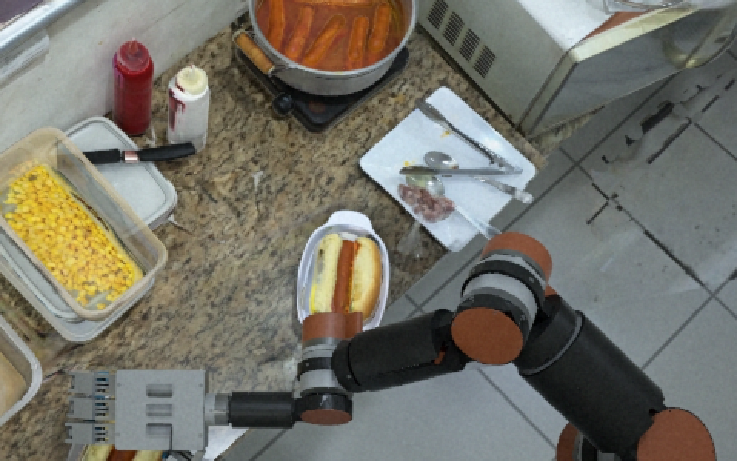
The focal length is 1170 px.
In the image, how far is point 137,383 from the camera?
1.460m

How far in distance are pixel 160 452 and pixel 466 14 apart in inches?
38.29

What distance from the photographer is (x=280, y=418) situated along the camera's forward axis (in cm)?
144.9

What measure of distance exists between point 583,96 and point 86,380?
1081 millimetres

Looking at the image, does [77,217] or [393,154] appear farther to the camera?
[393,154]

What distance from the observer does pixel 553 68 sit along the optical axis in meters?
1.981

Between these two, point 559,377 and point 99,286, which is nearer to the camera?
point 559,377

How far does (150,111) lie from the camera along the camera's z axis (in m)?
1.841

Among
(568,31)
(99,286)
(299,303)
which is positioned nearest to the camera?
(99,286)

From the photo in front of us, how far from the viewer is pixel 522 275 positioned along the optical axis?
1.364 m

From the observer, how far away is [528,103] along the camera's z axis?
210.0cm

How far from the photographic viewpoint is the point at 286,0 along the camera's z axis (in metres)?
1.916

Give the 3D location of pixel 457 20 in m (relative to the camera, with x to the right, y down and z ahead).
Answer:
(0.161, -0.380, 2.124)

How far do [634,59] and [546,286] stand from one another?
76.8 centimetres

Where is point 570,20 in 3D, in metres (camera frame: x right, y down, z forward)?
(0.333, -0.347, 1.953)

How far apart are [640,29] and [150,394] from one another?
1.039 m

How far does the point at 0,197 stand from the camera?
65.65 inches

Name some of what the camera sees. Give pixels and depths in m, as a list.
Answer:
- white tray (385, 168): 1.935 m
- hot dog (366, 295): 1.765 m
